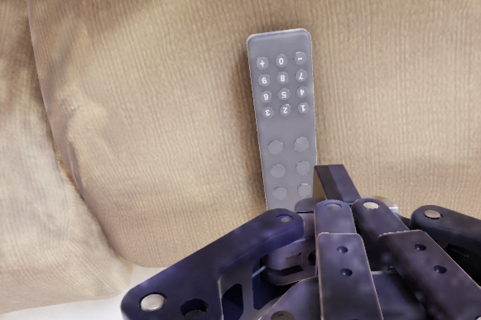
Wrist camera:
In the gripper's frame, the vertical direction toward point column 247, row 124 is down.
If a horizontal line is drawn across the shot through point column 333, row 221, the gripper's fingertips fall above it.
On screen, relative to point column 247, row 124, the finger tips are lower.
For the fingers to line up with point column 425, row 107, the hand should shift 10.5 cm right.
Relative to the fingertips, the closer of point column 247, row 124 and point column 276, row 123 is point column 276, row 123.
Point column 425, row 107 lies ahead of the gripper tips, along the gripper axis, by 15.6 cm.
